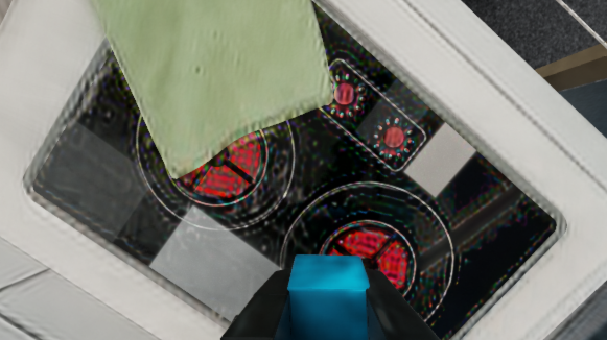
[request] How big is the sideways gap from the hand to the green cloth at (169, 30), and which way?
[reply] left by 8.3 cm
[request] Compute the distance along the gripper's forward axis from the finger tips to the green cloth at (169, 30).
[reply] 4.5 cm
